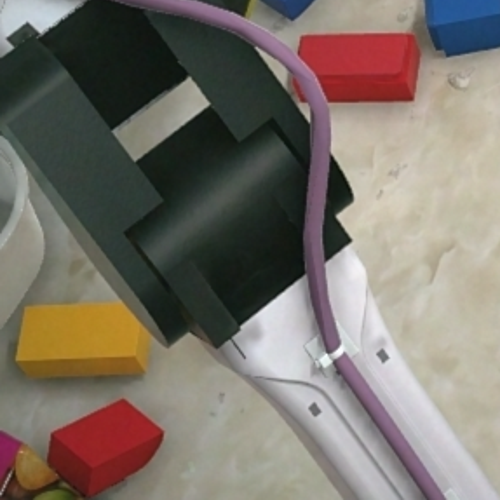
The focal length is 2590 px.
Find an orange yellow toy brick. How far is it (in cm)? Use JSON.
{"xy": [42, 333], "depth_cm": 133.1}
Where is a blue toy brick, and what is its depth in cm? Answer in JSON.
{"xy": [455, 18], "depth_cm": 138.8}
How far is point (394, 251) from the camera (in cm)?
135.1
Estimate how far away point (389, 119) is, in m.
1.397
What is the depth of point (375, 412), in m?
0.976
